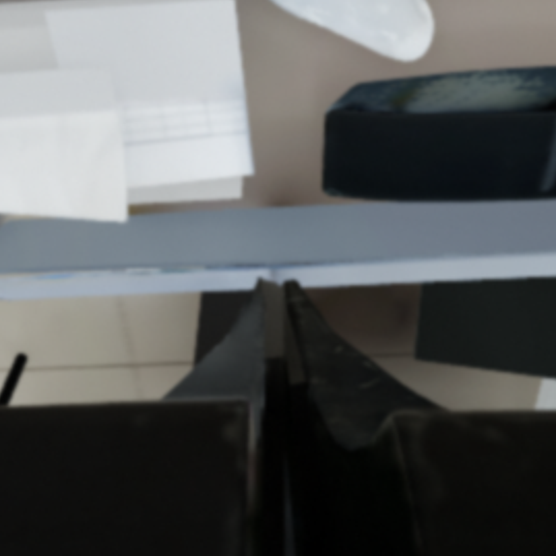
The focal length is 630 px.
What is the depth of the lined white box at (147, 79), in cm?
19.6
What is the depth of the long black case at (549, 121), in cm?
22.1
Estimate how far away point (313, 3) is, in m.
0.20
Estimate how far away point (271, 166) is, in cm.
24.7
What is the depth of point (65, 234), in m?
0.25
